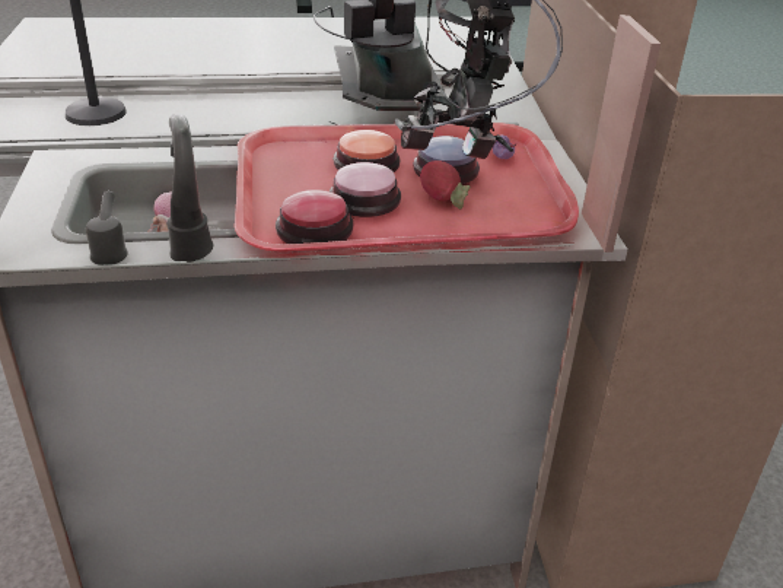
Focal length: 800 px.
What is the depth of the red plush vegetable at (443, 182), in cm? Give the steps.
Actual span ≈ 6.3 cm
Endpoints: (421, 173), (467, 192)
Apparent span = √((467 − 421)² + (192 − 173)²) = 50 px
Depth = focal length × actual span ÷ apparent span = 800 × 6.3 ÷ 50 = 100.8 cm
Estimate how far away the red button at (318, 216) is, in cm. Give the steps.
Actual span ≈ 8.1 cm
Endpoints: (278, 216), (351, 216)
Apparent span = 351 − 278 = 73 px
Depth = focal length × actual span ÷ apparent span = 800 × 8.1 ÷ 73 = 88.8 cm
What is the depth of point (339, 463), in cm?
111.0
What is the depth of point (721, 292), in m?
1.029
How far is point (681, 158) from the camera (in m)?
0.902
